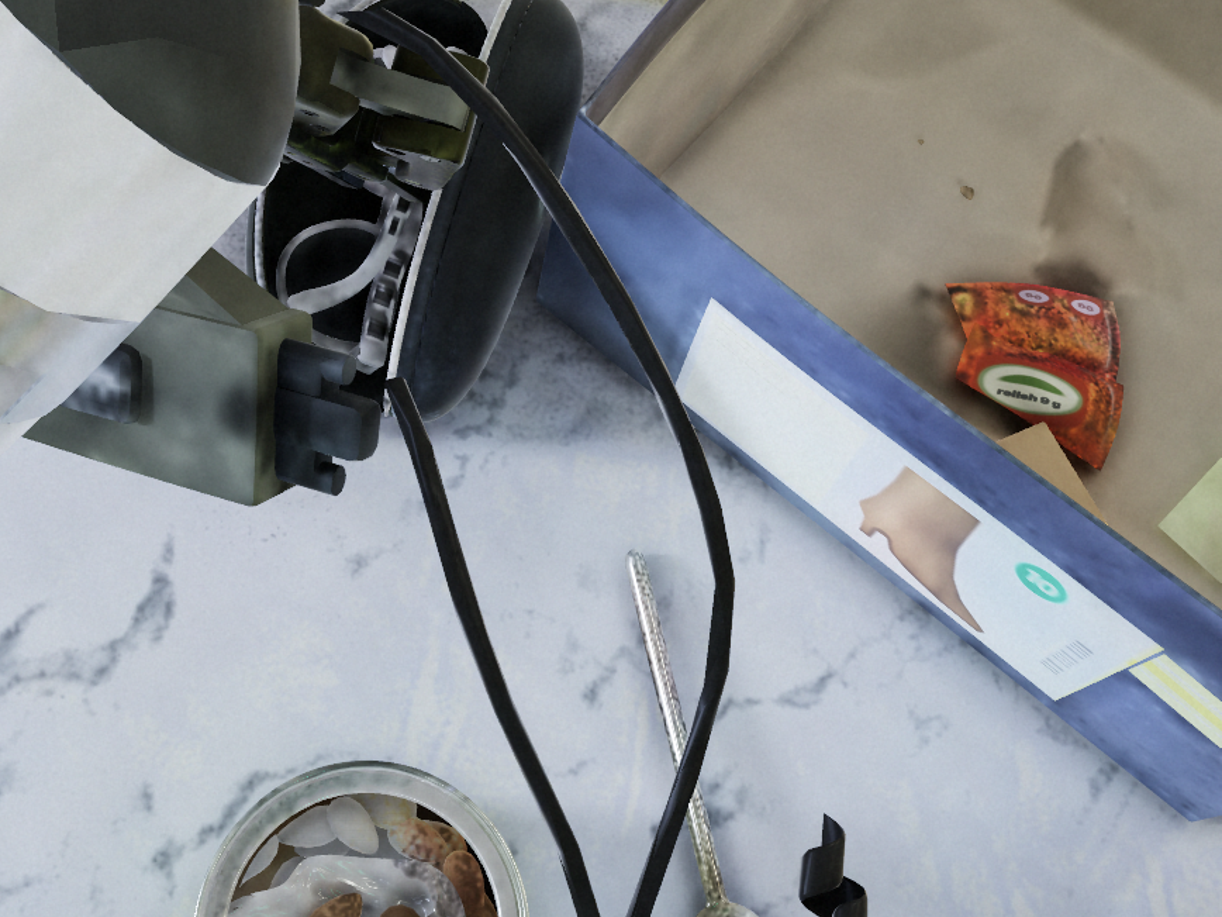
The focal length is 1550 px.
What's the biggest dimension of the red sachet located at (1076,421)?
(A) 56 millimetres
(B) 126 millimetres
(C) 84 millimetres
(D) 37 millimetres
(A) 56 millimetres
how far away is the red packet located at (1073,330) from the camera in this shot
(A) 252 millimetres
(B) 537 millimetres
(B) 537 millimetres
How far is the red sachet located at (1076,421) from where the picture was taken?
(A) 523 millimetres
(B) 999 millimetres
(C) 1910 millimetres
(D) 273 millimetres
(A) 523 millimetres
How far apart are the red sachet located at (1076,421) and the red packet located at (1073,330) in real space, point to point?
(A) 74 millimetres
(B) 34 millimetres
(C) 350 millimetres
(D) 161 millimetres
(B) 34 millimetres
